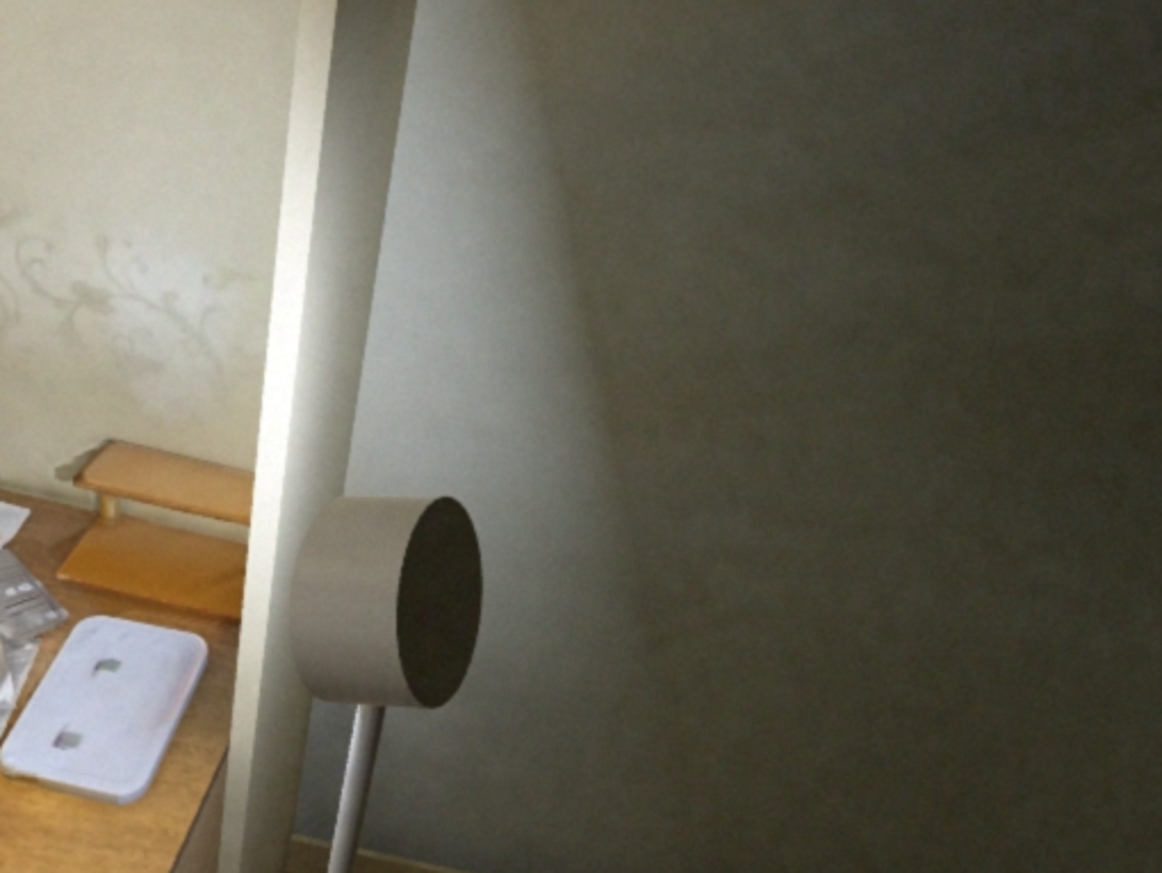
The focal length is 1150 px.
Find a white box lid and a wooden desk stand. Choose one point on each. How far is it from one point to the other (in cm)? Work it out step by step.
White box lid: at (103, 664), depth ≈ 150.1 cm
Wooden desk stand: at (115, 539), depth ≈ 169.2 cm
Offset across the image ≈ 14.9 cm
Depth offset = 169.2 - 150.1 = 19.1 cm
Distance = √(offset across the image² + depth offset²) = √(14.9² + 19.1²) = 24.2 cm
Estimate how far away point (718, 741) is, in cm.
192.3
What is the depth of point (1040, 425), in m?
1.552
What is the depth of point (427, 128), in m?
1.394
